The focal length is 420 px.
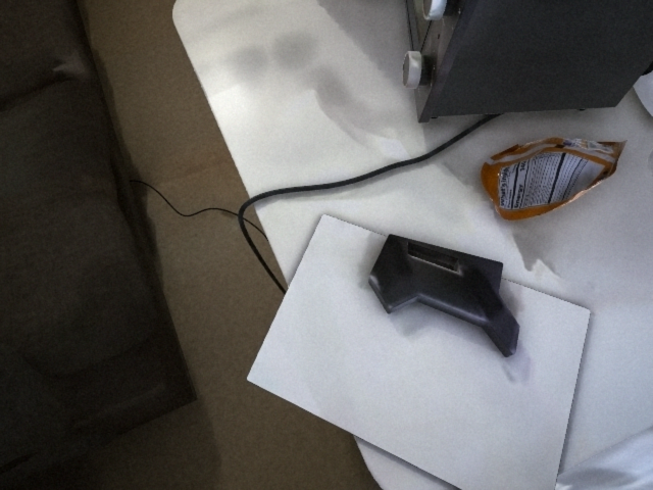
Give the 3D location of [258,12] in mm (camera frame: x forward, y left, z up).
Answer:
(625, 101, 345)

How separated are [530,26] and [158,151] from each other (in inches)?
52.43

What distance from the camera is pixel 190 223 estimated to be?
1.34 metres

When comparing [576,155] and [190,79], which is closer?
[576,155]

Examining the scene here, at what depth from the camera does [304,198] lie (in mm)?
496

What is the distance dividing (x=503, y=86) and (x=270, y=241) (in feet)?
1.00

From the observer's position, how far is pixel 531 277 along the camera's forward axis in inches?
17.33

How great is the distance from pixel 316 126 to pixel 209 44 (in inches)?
8.63

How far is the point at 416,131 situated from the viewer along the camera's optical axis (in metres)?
0.52

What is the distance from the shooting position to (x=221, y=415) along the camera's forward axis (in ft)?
3.64

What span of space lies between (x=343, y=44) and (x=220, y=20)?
0.625 ft

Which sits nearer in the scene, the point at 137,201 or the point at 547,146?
the point at 547,146

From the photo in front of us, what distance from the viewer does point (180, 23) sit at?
627 mm

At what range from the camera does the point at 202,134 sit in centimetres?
148.1

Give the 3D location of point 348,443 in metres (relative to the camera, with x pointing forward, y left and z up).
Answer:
(1.064, -0.055, -0.501)

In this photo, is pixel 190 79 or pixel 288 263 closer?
pixel 288 263

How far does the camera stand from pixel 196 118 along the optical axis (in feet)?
4.95
